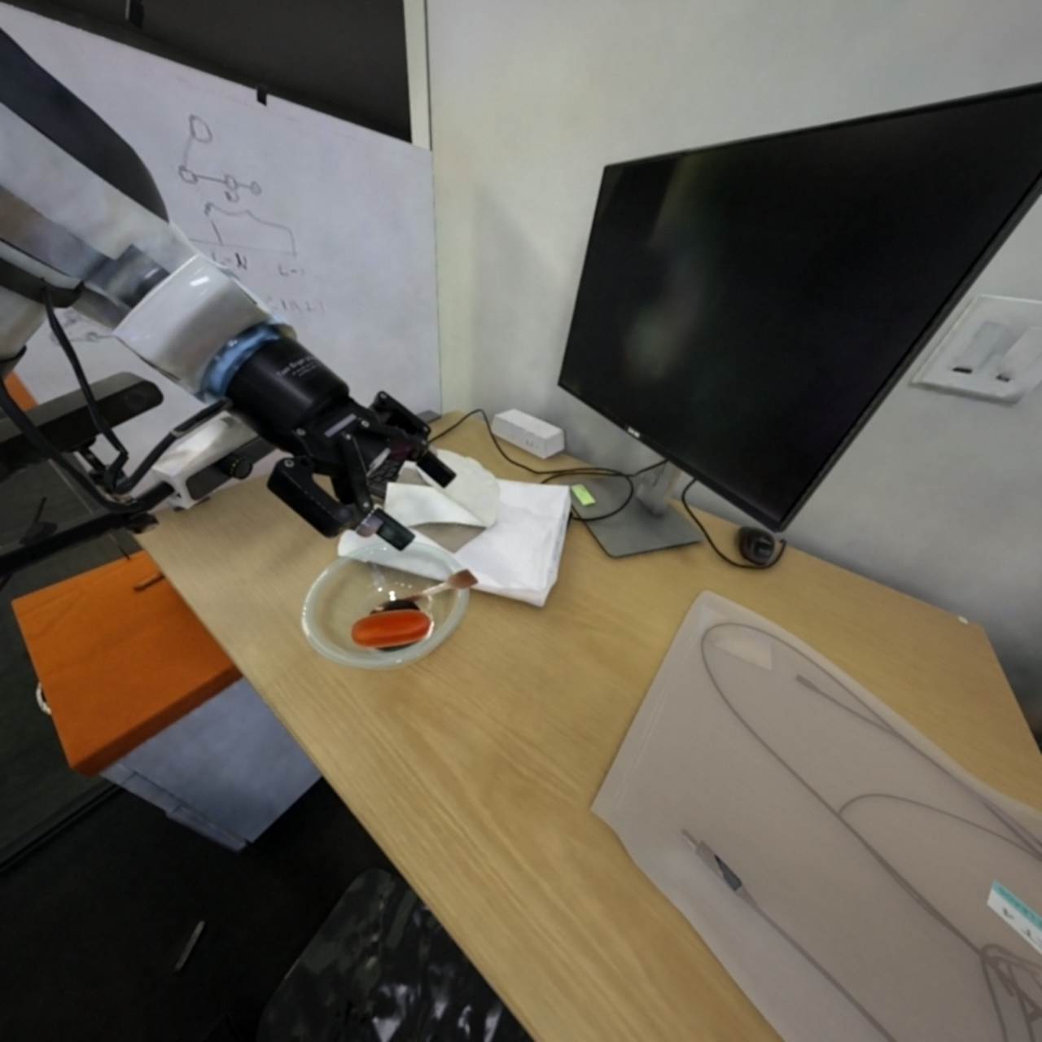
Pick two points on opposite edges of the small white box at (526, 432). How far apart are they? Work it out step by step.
Real span ~ 20.4 cm
Endpoints: (492, 417), (565, 449)
Span in the image = sqrt((565 - 492)**2 + (449 - 417)**2) = 80 px
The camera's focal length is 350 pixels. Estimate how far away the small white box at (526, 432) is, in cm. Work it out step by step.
Distance = focal length * real span / span in the image = 350 * 20.4 / 80 = 89.2 cm
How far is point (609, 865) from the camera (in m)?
0.297
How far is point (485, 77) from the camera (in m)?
0.691
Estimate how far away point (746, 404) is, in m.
0.418
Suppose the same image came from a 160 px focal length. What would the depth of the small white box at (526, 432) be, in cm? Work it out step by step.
Distance = focal length * real span / span in the image = 160 * 20.4 / 80 = 40.8 cm
